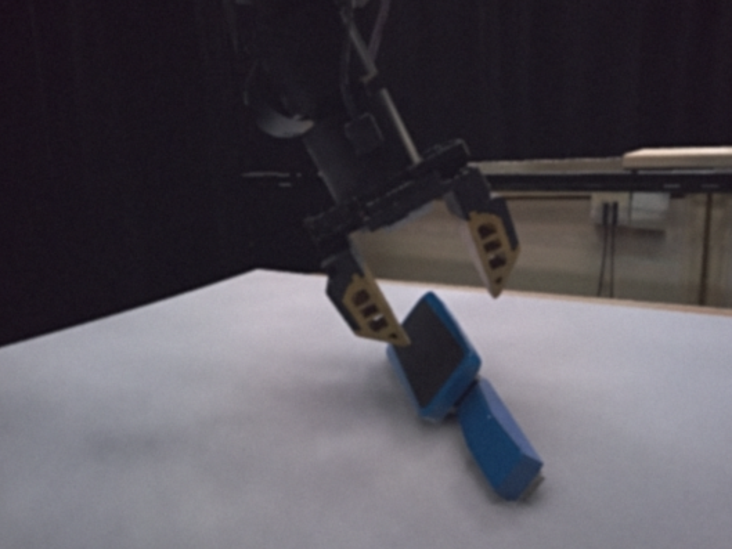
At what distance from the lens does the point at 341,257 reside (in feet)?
1.181

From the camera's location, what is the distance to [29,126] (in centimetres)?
152.3

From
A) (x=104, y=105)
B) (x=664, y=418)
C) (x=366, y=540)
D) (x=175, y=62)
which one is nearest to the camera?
(x=366, y=540)

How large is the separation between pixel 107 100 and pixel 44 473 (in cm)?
171.0

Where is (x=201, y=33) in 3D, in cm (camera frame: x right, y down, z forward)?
(-42.4, -61.9, 162.2)

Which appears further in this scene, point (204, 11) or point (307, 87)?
point (204, 11)

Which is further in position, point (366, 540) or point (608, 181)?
point (608, 181)

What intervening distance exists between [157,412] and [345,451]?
0.464 ft

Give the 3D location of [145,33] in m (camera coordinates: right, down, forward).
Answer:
(-0.675, -0.738, 1.931)

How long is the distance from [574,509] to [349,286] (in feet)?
0.544

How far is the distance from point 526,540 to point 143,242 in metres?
1.918

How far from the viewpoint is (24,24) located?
1.493 m

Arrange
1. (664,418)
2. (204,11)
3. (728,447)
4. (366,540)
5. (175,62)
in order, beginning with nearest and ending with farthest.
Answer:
(366,540) < (728,447) < (664,418) < (204,11) < (175,62)

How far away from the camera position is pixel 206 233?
6.626 feet

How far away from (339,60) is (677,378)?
0.301 meters

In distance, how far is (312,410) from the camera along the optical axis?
39.9cm

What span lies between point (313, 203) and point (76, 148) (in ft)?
2.097

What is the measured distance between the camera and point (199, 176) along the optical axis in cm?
198.2

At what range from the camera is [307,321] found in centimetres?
60.4

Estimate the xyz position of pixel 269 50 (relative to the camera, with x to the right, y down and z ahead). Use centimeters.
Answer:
(-5.3, -12.3, 34.7)

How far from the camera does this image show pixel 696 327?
520mm

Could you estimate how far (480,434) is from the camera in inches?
12.40

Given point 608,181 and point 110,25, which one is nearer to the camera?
point 608,181
